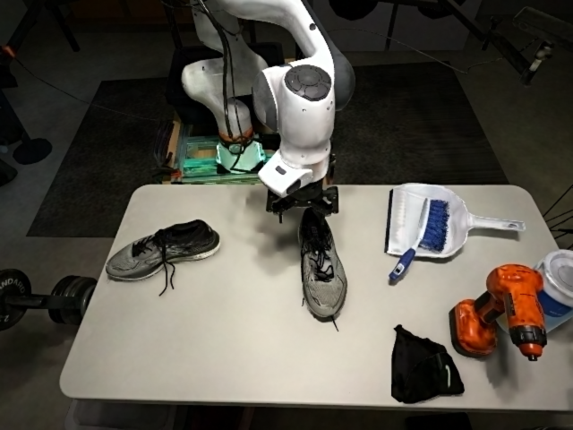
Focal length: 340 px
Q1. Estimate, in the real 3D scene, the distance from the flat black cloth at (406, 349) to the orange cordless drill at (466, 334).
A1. ~12.8 cm

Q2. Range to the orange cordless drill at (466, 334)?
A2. ~71.0 cm

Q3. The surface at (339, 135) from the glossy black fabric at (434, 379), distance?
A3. ~202.1 cm

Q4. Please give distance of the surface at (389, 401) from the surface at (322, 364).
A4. ~15.0 cm

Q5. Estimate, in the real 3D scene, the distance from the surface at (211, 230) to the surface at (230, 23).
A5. ~52.7 cm

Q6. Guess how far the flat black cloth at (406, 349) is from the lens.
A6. ~74.8 cm

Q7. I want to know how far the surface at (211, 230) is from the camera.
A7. ~88.1 cm

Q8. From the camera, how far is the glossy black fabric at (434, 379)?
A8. ~69.0 cm

